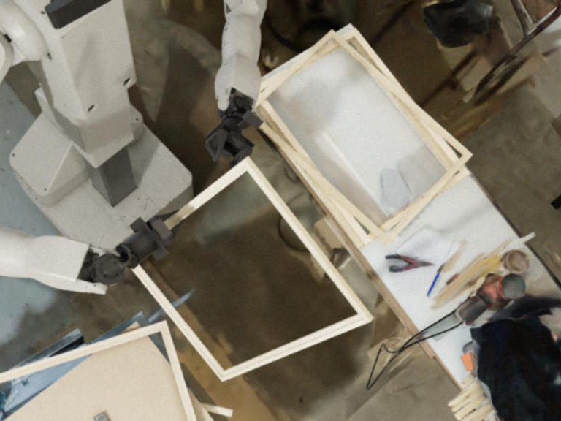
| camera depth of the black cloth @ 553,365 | 2.19 m |
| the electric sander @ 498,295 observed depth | 2.31 m |
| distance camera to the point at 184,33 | 3.55 m |
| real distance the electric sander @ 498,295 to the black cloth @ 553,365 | 0.25 m |
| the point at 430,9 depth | 3.27 m |
